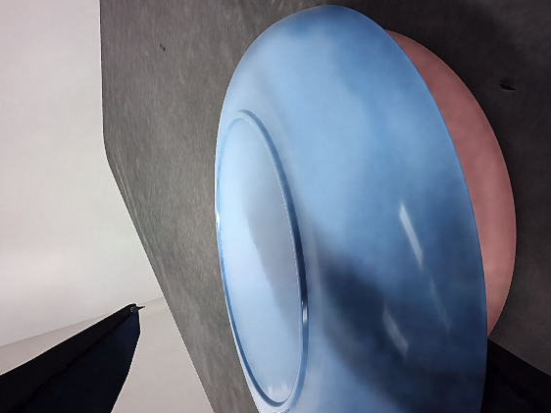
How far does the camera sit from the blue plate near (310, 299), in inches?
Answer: Depth: 4.3 in.
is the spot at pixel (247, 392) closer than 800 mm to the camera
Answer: yes
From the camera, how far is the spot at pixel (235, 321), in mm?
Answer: About 207 mm.
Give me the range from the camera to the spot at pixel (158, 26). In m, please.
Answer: Estimated at 0.426 m.
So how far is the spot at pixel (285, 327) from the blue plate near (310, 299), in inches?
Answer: 1.1 in
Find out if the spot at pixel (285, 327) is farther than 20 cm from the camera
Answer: no
